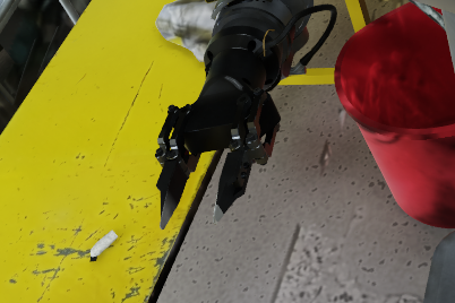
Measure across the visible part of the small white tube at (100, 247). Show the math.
Actual span ≈ 3.8 cm
Edges: (90, 258), (114, 232)
Span in pixels = √((114 - 90)² + (258 - 232)²) = 35 px
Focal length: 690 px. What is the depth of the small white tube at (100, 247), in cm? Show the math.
Depth = focal length × actual span / span in pixels = 690 × 3.8 / 35 = 74.9 cm
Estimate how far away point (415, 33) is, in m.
1.233
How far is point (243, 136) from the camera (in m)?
0.517
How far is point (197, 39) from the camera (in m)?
0.901
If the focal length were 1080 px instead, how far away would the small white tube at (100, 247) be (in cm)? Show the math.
Depth = focal length × actual span / span in pixels = 1080 × 3.8 / 35 = 117.3 cm
